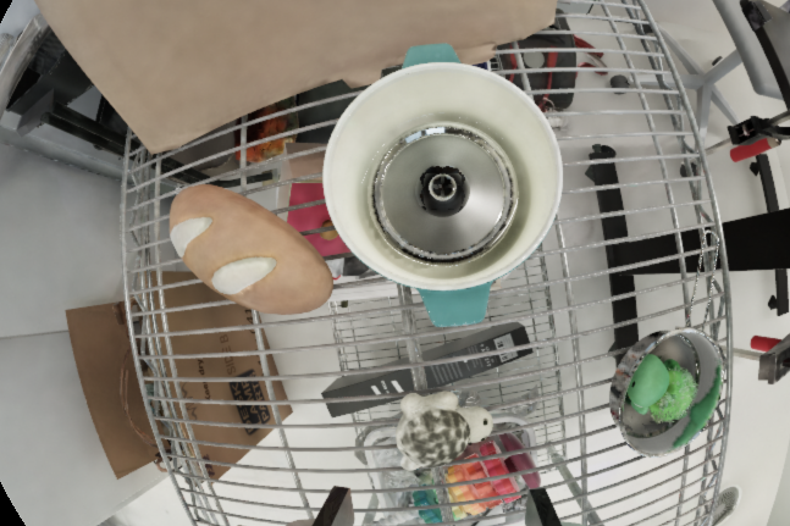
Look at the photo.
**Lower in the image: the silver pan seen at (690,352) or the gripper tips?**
The gripper tips are lower in the image.

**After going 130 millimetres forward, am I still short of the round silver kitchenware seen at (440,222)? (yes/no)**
No.

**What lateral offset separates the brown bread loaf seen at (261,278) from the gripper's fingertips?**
From here, 101 millimetres to the left.

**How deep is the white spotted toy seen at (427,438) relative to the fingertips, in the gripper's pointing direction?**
46 millimetres ahead.

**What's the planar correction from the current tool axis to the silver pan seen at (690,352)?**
It's 198 millimetres to the right and 42 millimetres up.

